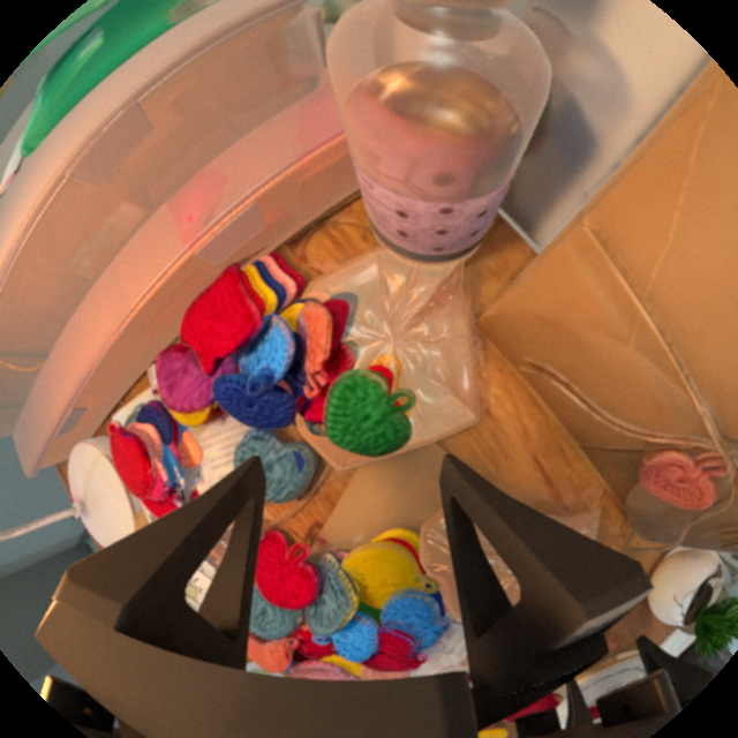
Query: Roughly how far is the small green potted plant at <660, 582> from the clear container at <472, 111> in the actual scene? Tell me briefly.
Result: My estimate is 30.6cm.
Query: Could you estimate how far the small green potted plant at <660, 582> is from the camera? Tell me briefly.
Result: Somewhere near 12.9cm.
Query: Where along the depth axis is the clear container at <472, 111>, counting from the camera? Tell me briefly.
Result: It's 5.6cm away.
Query: is the camera less than 2.6cm away from the point at <616, 197>
Result: no
Query: Need depth of the point at <646, 373> from the camera. Tell me briefly.
Result: It's 8.6cm away.
Query: If I'm looking through this camera, how far away is the point at <294, 52>? Tell me briefly.
Result: It's about 9.0cm away.
Query: For the point at <659, 362> and the point at <414, 242>, whose distance to the camera is larger? Tell me briefly.
Result: That's the point at <414, 242>.
Query: Say how far the point at <659, 362> is from the point at <542, 367>. Tell me briefly.
Result: About 6.3cm, straight-line.
